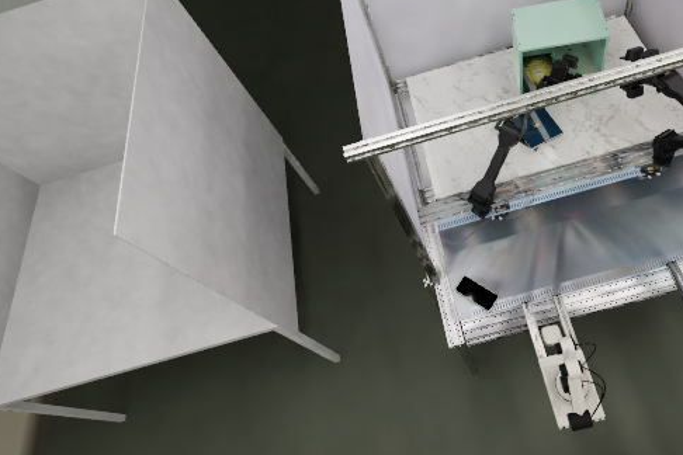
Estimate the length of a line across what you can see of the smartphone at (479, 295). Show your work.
True span ≈ 15.4 cm
Endpoints: (458, 282), (494, 304)
Span in the image = √((494 - 458)² + (304 - 282)²) = 42 px
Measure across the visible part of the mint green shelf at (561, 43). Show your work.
True span ≈ 38.1 cm
Endpoints: (513, 52), (609, 35)
Span in the image = √((609 - 513)² + (52 - 35)²) = 97 px
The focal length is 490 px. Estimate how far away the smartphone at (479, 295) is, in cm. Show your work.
Distance from the camera = focal length · true span / span in the image = 490 · 15.4 / 42 = 179.7 cm
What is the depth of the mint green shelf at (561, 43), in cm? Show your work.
Distance from the camera = focal length · true span / span in the image = 490 · 38.1 / 97 = 192.5 cm
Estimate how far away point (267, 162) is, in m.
2.319
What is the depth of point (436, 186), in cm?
209.5
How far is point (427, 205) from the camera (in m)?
2.054
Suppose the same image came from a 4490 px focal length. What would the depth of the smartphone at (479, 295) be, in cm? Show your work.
Distance from the camera = focal length · true span / span in the image = 4490 · 15.4 / 42 = 1646.3 cm
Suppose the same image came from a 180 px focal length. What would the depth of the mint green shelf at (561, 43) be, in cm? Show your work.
Distance from the camera = focal length · true span / span in the image = 180 · 38.1 / 97 = 70.7 cm
